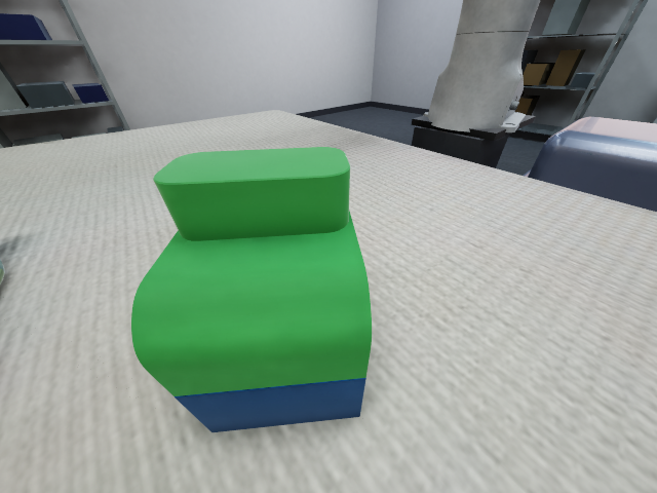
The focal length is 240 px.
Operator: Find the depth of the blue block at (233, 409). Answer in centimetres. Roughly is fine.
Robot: 9
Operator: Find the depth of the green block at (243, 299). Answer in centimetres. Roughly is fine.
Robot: 7
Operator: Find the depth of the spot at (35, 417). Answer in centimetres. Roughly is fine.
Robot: 11
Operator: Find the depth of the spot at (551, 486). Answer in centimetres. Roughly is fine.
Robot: 9
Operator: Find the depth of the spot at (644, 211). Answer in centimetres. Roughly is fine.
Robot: 23
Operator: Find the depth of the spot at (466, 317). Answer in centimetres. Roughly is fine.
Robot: 14
